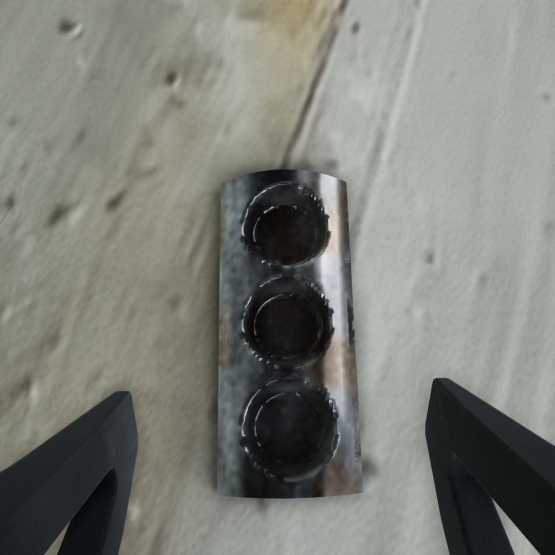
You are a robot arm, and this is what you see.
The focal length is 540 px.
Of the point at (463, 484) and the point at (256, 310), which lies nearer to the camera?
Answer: The point at (463, 484)
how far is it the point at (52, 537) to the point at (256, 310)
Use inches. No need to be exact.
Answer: 3 inches
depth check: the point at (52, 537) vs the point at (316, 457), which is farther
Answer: The point at (316, 457)
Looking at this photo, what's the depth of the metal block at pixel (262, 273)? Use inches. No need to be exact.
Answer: 5 inches
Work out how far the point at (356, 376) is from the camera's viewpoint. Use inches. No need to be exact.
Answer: 5 inches
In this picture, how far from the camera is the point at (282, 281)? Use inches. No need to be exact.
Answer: 5 inches
